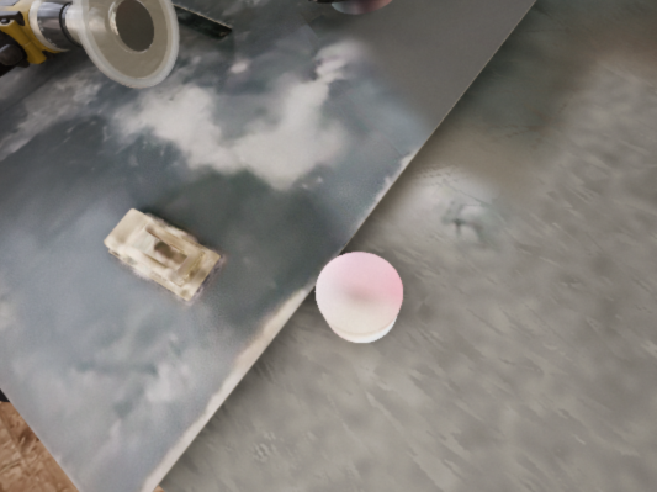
The width across the short pale pink cylinder works out to 0.055 m.
From where the picture was taken, the short pale pink cylinder is about 0.238 m away.
